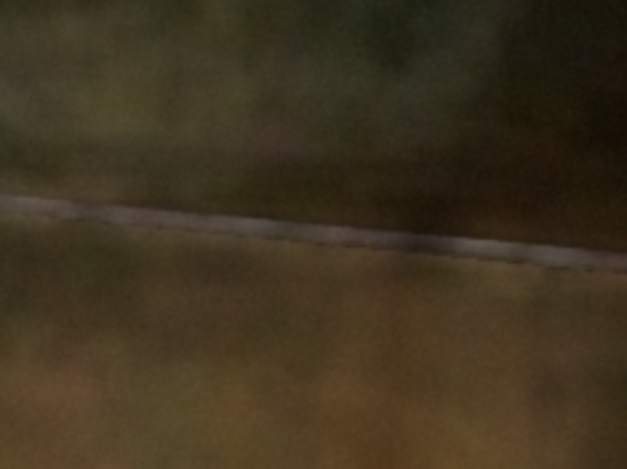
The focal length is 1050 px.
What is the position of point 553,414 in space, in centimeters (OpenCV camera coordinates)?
(4.4, 3.3, 20.2)

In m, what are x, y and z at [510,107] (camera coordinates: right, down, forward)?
(0.034, -0.022, 0.192)

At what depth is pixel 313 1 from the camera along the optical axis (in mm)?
178

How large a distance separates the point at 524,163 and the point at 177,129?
0.07 metres

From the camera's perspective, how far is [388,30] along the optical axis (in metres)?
0.18

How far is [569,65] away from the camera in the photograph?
7.17 inches

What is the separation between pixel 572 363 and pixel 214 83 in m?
0.09

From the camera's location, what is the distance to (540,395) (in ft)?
0.67

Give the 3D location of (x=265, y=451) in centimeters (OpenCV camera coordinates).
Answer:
(-0.9, 4.1, 20.0)

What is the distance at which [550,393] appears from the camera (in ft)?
0.67

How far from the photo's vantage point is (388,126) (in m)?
0.20

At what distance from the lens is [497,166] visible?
0.20 metres

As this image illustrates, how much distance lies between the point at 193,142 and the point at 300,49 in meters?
0.04

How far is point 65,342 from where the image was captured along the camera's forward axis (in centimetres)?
21.6

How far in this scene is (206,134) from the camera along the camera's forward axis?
0.21 m

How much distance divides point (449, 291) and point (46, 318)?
0.08 m
